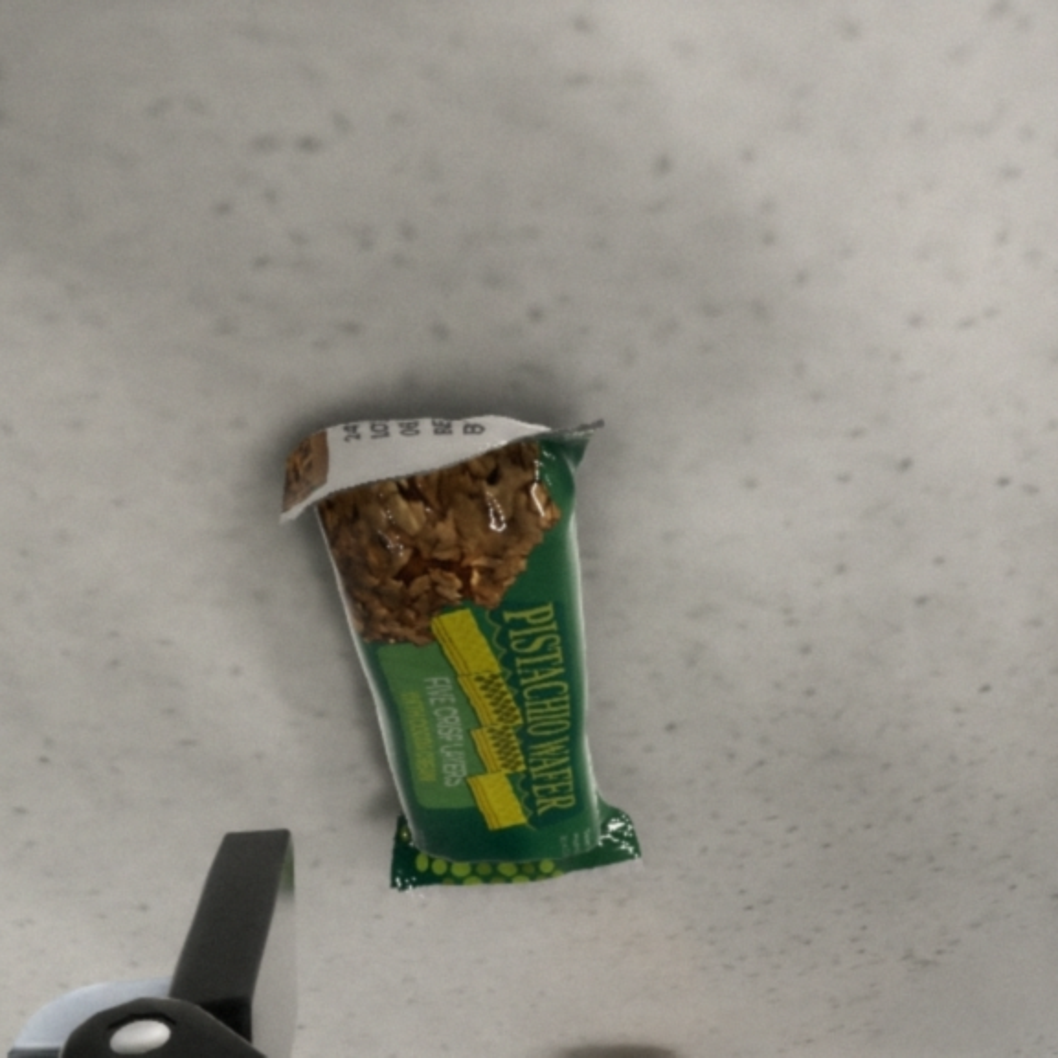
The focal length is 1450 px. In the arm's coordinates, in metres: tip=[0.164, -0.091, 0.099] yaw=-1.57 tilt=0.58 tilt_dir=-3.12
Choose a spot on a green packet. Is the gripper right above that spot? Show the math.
Green packet: pixel (456, 596)
Going straight down, the gripper lands at: (584, 343)
Error right in the picture ≈ -0.021 m
Error up in the picture ≈ -0.033 m
Picture right, in the arm's axes = (cos(yaw), sin(yaw)) = (cos(-1.57), sin(-1.57)) = (0.001, -1.000)
Picture up, in the arm's axes = (-sin(yaw), cos(yaw)) = (1.000, 0.001)
Move = error right * picture right + error up * picture up = -0.021 * (0.001, -1.000) + (-0.033) * (1.000, 0.001) = (-0.033, 0.021) m
Target = tip + move = (0.164, -0.091) + (-0.033, 0.021) = (0.131, -0.070) m
Distance to move = sqrt((-0.033)^2 + 0.021^2) = 0.039 m
Lined up (within 0.02 m)? 0.039 >= 0.02, so no
